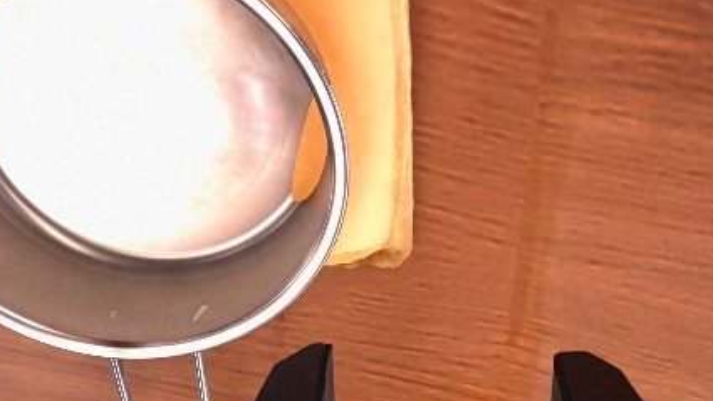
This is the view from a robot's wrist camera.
How far is the silver pot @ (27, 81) laterally from where the fingertips are?
left 95 millimeters
Please estimate how far the silver pot lies ahead of the gripper tips along its pointing axis.
62 millimeters
What horizontal-and-vertical displacement aligns the gripper with pixel (183, 180)?
left 62 millimeters, up 10 millimeters
How much left-right adjustment before the fingers are lined up with pixel (163, 128)?
left 65 millimeters
What is the remaining forward travel for the fingers to reach pixel (183, 180)?
61 millimeters
How far forward of the tool tip is pixel (163, 128), along the tool axis?
62 millimeters
